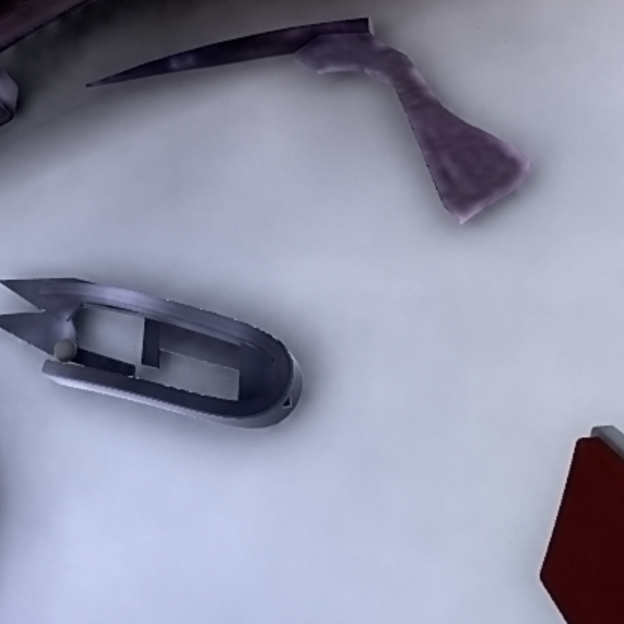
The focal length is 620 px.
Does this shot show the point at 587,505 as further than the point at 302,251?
No

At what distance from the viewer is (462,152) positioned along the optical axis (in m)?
0.155

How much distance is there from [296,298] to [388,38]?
9.9 cm

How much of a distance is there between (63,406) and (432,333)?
10.1 cm

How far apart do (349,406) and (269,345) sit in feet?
0.075

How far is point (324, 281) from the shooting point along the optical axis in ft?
0.509

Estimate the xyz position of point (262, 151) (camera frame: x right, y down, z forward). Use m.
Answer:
(-0.014, -0.049, 0.182)

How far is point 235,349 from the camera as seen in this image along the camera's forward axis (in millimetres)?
149

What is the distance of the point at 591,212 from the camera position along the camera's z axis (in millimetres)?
143

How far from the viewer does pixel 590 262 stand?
0.452 feet

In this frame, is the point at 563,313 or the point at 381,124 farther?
the point at 381,124

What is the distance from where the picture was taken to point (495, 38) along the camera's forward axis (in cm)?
17.9

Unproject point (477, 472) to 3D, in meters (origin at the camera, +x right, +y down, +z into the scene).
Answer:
(0.035, 0.033, 0.124)

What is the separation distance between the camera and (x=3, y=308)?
0.604ft

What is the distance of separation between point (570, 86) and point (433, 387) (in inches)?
3.92

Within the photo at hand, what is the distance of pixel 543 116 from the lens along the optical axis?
0.160m

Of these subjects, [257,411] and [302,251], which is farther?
[302,251]
